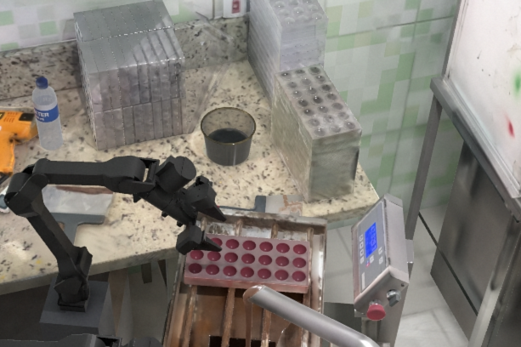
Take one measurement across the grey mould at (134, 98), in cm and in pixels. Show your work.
Actual size ≈ 30.3 cm
Edge pixels: (124, 35), (141, 142)
Size in the image = √((141 - 124)² + (142 - 35)²) = 108 px
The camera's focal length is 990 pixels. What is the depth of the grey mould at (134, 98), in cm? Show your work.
Depth = focal length · actual size / size in the image = 990 · 30.3 / 108 = 277.8 cm
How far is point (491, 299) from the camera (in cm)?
303.7
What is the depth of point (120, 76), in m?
2.573
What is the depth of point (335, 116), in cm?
252.8
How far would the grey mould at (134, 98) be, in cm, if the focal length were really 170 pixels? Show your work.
Depth = focal length · actual size / size in the image = 170 · 30.3 / 108 = 47.7 cm
